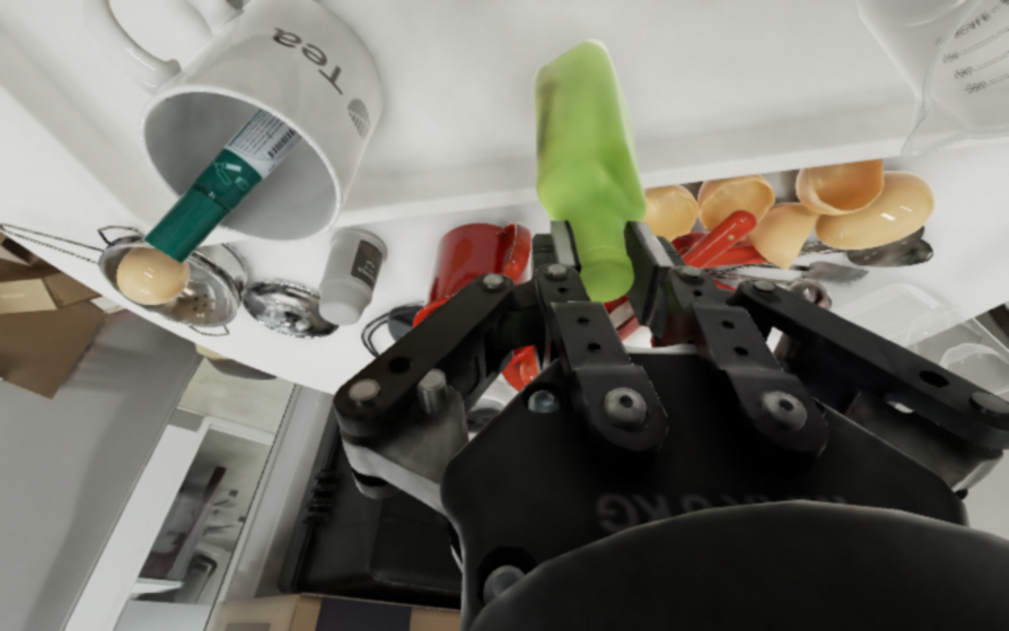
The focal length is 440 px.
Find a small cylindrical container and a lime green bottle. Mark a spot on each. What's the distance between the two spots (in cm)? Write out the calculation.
Small cylindrical container: at (361, 255), depth ≈ 33.8 cm
Lime green bottle: at (586, 196), depth ≈ 15.2 cm
Gap across the image ≈ 13.8 cm
Depth gap = 33.8 - 15.2 = 18.6 cm
Distance = sqrt(gap across the image^2 + depth gap^2) = sqrt(13.8^2 + 18.6^2) = 23.2 cm
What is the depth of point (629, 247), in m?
0.152
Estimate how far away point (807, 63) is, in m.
0.239
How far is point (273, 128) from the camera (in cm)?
20.8
